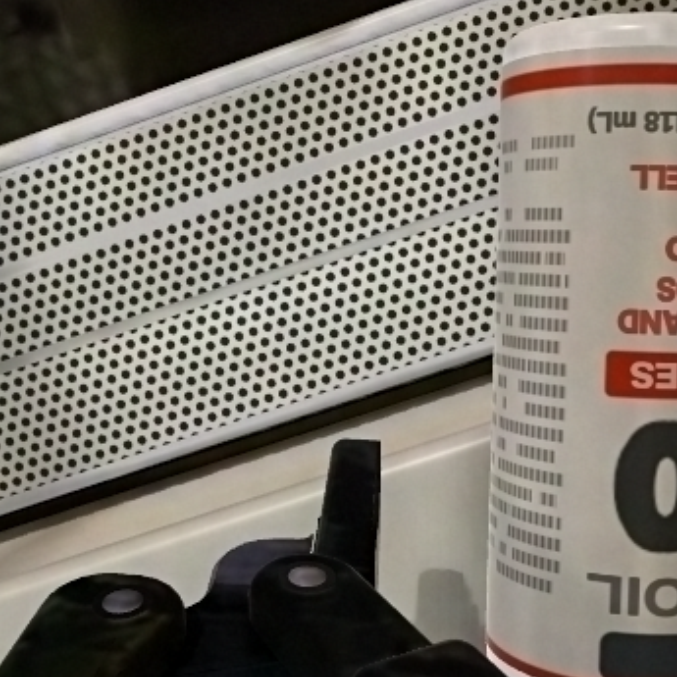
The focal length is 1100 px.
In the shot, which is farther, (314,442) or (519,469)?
(314,442)

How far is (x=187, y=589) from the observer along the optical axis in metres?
0.20

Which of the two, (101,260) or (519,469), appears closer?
(519,469)

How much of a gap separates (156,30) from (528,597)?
0.89 meters

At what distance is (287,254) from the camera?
36.2 cm

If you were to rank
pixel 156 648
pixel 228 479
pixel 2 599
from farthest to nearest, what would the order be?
pixel 228 479
pixel 2 599
pixel 156 648

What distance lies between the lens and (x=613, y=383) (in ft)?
0.49

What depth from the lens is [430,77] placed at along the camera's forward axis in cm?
35.0

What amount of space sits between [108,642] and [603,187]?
3.39 inches

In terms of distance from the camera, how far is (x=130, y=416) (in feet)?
1.23

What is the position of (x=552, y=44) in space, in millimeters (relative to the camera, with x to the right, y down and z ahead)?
(30, -41, 151)

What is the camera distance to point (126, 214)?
36.5 cm

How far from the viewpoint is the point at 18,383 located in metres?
0.38

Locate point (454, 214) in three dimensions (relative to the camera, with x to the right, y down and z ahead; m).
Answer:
(0.038, -0.040, 0.356)

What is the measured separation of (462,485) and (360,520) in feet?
0.20

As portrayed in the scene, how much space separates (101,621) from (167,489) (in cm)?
27.0

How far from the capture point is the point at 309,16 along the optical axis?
958 mm
